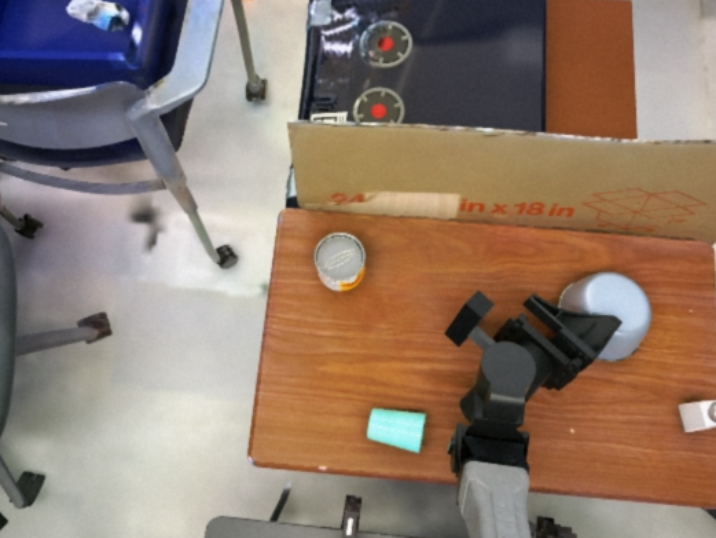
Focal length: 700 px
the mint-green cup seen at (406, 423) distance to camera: 2.8 feet
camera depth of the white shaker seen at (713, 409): 2.7 feet
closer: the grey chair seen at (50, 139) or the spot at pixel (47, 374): The grey chair seen at (50, 139)
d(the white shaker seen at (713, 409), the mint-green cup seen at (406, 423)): 1.2 feet
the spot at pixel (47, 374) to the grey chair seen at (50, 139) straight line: 2.3 feet
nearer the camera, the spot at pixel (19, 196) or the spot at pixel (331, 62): The spot at pixel (331, 62)
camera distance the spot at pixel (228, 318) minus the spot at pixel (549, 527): 2.7 feet
